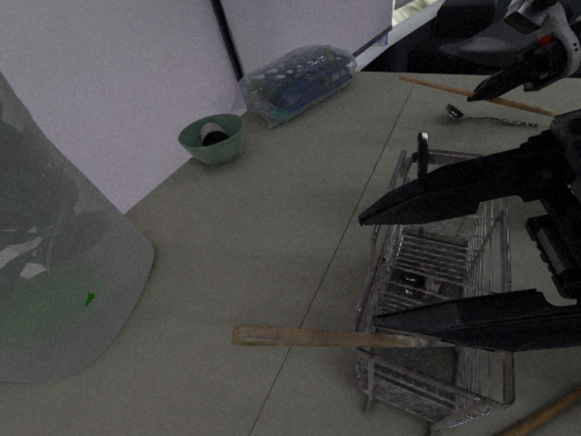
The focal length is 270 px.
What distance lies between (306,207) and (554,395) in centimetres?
36.3

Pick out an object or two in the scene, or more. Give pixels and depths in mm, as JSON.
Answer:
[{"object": "wooden chopstick", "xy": [284, 337], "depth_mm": 112}, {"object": "green bowl", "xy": [235, 141], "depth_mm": 550}, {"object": "clear plastic bag", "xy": [288, 86], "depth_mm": 595}, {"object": "silver wire basket", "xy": [440, 252], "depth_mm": 307}]

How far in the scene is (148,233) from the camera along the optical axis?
1.600ft

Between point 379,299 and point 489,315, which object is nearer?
point 489,315

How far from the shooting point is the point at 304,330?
12.0 cm

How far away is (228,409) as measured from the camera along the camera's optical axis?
0.276 metres

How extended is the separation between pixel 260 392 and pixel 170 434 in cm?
8.9

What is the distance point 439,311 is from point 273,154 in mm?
530

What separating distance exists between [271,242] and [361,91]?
1.751ft

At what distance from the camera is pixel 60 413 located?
31.8 cm

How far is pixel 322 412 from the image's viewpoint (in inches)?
9.91

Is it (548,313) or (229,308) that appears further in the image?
(229,308)

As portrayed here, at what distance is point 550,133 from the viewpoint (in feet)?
0.284

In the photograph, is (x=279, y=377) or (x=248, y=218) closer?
(x=279, y=377)

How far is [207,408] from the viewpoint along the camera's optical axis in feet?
0.926

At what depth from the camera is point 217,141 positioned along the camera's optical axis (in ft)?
1.814

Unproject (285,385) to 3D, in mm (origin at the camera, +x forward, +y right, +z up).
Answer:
(276, -1, -171)

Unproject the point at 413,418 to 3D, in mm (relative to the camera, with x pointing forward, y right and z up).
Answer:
(228, 115, -183)
